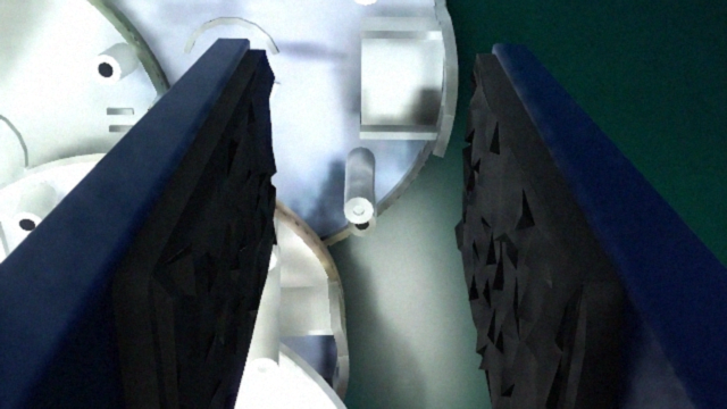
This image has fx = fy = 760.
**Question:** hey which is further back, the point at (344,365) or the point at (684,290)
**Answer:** point at (344,365)

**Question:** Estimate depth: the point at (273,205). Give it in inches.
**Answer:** 4

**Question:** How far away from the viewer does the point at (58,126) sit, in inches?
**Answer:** 6

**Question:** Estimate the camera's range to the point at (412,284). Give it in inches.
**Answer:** 7

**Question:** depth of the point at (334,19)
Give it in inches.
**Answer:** 6

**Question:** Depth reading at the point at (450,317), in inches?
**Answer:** 7

